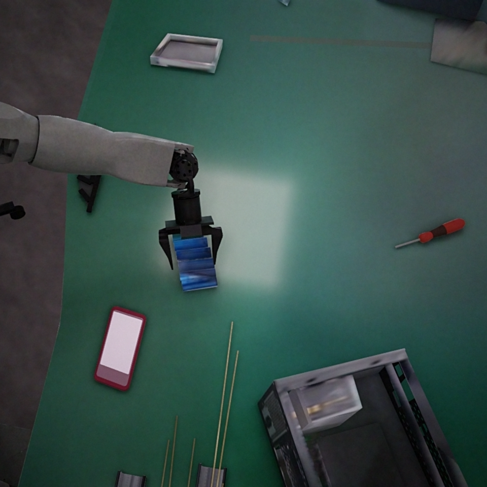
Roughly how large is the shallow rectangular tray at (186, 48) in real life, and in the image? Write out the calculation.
True size ≈ 17.3 cm
Edge pixels: (157, 47), (219, 56)
Apparent size = √((219 − 157)² + (56 − 47)²) = 63 px
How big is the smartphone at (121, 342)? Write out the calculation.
True size ≈ 17.7 cm
Edge pixels: (110, 386), (130, 310)
Apparent size = √((130 − 110)² + (386 − 310)²) = 79 px
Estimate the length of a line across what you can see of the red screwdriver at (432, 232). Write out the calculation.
True size ≈ 17.6 cm
Edge pixels: (395, 247), (464, 221)
Apparent size = √((464 − 395)² + (247 − 221)²) = 74 px
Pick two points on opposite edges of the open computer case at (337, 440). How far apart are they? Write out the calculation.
True size ≈ 32.9 cm
Edge pixels: (273, 456), (435, 417)
Apparent size = √((435 − 273)² + (456 − 417)²) = 167 px
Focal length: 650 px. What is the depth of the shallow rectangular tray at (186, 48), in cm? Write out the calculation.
Depth = focal length × true size ÷ apparent size = 650 × 17.3 ÷ 63 = 178.5 cm
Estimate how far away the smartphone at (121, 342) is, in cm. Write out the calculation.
Depth = focal length × true size ÷ apparent size = 650 × 17.7 ÷ 79 = 145.6 cm
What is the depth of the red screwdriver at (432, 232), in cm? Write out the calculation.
Depth = focal length × true size ÷ apparent size = 650 × 17.6 ÷ 74 = 154.6 cm
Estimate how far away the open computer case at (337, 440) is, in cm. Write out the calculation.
Depth = focal length × true size ÷ apparent size = 650 × 32.9 ÷ 167 = 128.1 cm
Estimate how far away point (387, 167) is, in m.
1.66
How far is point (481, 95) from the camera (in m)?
1.75
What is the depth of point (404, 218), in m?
1.59
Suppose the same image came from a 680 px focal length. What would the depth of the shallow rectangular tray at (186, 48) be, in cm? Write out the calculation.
Depth = focal length × true size ÷ apparent size = 680 × 17.3 ÷ 63 = 186.7 cm
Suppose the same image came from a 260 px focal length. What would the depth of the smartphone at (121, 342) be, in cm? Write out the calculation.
Depth = focal length × true size ÷ apparent size = 260 × 17.7 ÷ 79 = 58.3 cm
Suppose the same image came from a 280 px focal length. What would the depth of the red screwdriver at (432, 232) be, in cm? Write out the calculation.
Depth = focal length × true size ÷ apparent size = 280 × 17.6 ÷ 74 = 66.6 cm
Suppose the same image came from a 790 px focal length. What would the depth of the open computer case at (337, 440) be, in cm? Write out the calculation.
Depth = focal length × true size ÷ apparent size = 790 × 32.9 ÷ 167 = 155.6 cm
